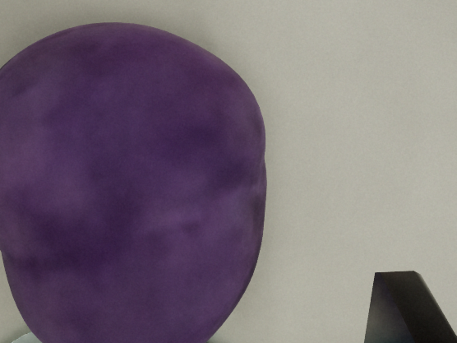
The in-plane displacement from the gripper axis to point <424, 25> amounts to 8 centimeters right and 3 centimeters up.
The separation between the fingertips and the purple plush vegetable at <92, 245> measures 1 centimeter.
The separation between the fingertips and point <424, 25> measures 11 centimeters.
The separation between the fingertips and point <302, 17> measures 9 centimeters.
